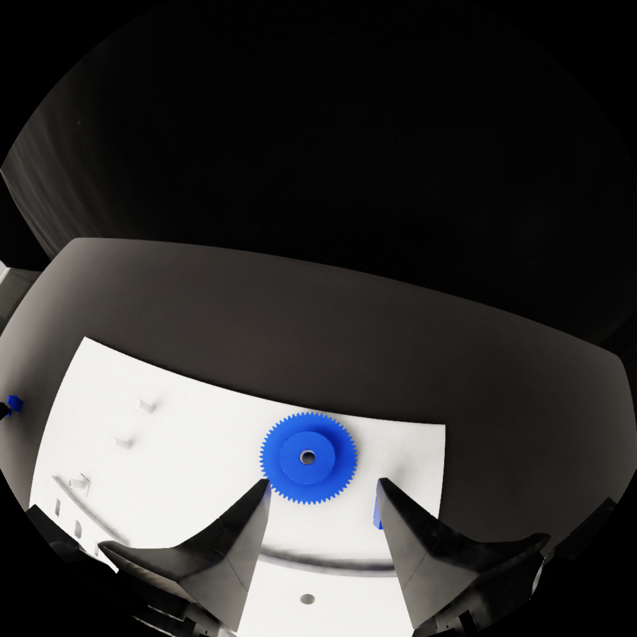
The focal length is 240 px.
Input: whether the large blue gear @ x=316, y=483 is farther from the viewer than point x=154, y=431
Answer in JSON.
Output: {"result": false}
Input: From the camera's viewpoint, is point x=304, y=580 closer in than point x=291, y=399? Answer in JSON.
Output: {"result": true}
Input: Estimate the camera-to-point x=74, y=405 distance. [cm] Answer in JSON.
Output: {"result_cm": 14.6}
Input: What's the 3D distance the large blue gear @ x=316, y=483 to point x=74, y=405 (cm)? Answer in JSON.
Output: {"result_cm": 24.9}
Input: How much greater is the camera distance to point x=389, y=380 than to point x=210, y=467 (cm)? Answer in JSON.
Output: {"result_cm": 4.7}
